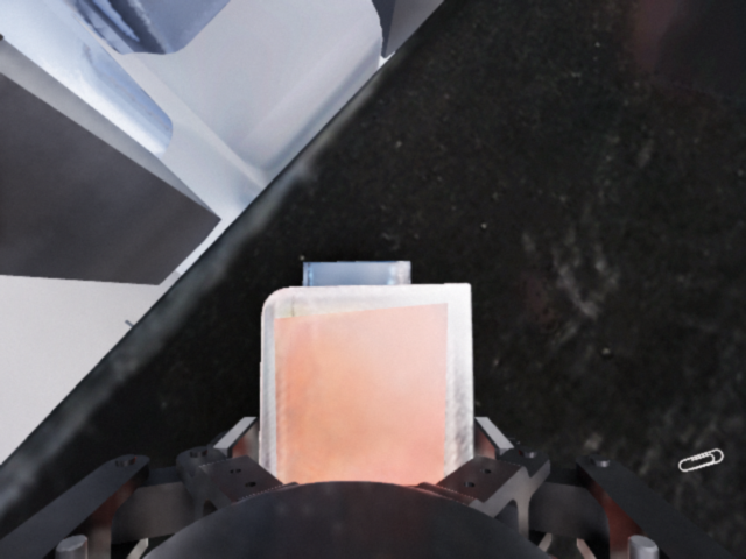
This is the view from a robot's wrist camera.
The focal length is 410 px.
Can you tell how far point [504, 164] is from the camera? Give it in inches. around 9.1 inches
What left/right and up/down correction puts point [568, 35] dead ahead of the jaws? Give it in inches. right: 4.6 inches, up: 8.3 inches
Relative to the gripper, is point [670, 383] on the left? no
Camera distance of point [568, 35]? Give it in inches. around 9.3 inches
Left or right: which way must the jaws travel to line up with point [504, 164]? right
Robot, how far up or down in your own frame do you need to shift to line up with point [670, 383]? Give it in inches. up: 0.4 inches
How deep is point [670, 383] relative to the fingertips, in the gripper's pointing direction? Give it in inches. around 2.4 inches
